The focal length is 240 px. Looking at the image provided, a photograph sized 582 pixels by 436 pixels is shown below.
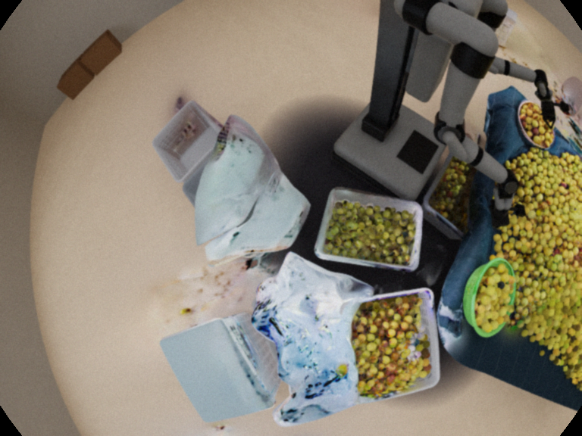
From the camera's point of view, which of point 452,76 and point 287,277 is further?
point 287,277

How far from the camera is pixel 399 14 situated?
1.177 ft

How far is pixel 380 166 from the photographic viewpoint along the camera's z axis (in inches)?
40.20

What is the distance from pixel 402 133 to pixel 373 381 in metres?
1.119

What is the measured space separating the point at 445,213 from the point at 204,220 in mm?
1065

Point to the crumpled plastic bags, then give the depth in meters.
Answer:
(314, 300), 0.901 meters

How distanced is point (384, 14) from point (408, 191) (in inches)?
28.76

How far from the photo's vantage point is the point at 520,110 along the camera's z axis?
669mm

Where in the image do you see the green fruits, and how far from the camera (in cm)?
(344,232), 99.4 cm

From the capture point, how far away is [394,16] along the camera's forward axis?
454 mm

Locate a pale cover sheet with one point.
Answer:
[280, 205]

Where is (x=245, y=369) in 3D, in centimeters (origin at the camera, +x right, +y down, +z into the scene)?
(-17.4, 58.5, 78.5)

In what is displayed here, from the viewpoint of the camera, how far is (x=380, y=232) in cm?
93.3

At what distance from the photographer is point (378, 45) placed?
1.946 feet

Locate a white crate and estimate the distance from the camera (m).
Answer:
[416, 386], 0.690 m

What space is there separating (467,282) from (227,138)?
112.8 cm

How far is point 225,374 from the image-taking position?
0.791m

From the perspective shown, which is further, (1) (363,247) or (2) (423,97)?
(1) (363,247)

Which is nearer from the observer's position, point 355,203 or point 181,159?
point 355,203

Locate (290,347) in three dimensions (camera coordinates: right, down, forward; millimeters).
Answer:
(-1, 475, 790)

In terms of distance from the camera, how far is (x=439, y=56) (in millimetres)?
448
